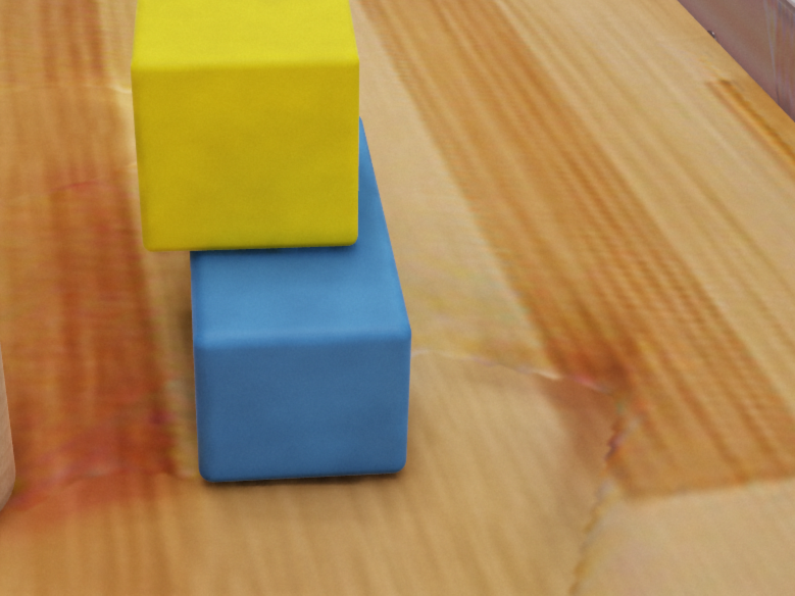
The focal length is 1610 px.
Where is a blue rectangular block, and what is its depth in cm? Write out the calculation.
Pixel: (264, 361)
Opposite edges: (191, 303), (402, 294)
Apparent size = sqrt((402 - 191)^2 + (303 - 294)^2) = 211 px
True size: about 2.9 cm
Depth = focal length * true size / apparent size = 1610 * 2.9 / 211 = 22.1 cm
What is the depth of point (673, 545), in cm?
22.0
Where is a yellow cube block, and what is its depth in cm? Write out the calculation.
Pixel: (210, 63)
Opposite edges: (133, 112), (358, 105)
Apparent size = sqrt((358 - 133)^2 + (112 - 105)^2) = 225 px
True size: about 3.1 cm
Depth = focal length * true size / apparent size = 1610 * 3.1 / 225 = 22.2 cm
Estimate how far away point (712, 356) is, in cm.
25.6
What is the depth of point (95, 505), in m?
0.23
